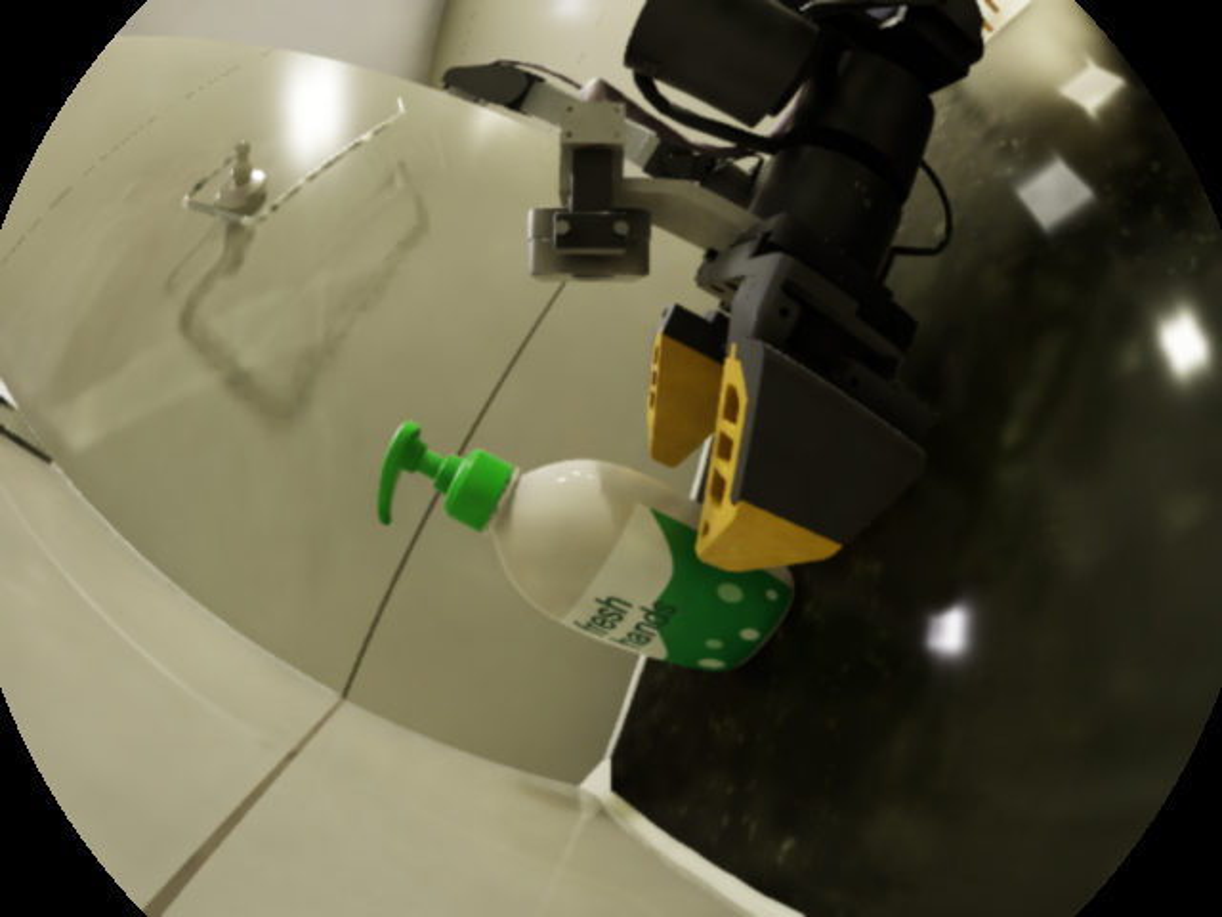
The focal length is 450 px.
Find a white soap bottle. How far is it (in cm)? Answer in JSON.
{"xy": [564, 558], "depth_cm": 15.5}
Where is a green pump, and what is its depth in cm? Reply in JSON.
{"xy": [470, 476], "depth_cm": 15.3}
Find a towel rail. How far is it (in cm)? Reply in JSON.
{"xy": [251, 180], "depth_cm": 24.7}
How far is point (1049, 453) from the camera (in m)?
0.093
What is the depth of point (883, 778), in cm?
9.5
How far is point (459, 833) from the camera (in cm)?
10.5
